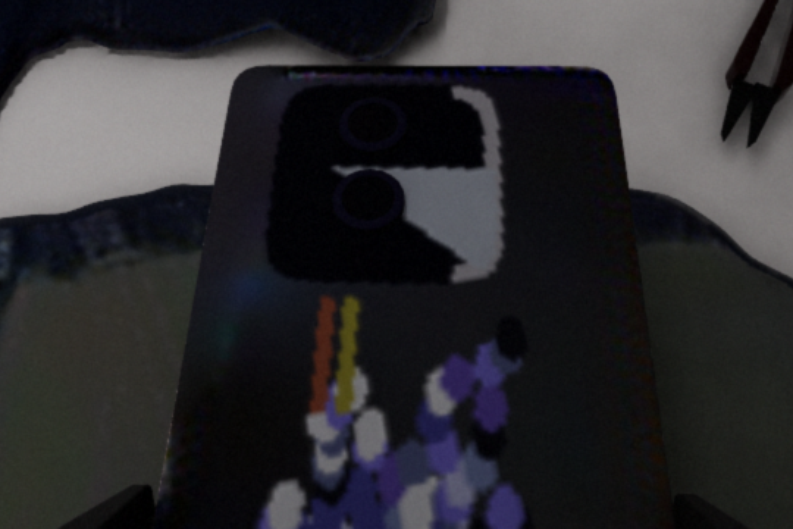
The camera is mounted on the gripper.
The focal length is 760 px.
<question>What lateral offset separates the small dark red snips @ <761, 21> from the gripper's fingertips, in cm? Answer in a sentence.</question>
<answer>The lateral move that lines the hand up with the small dark red snips @ <761, 21> is 12.4cm to the right.</answer>
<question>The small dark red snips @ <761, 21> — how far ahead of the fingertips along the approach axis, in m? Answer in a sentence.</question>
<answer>The fingertips would draw even with the small dark red snips @ <761, 21> after a forward move of 0.200m.</answer>
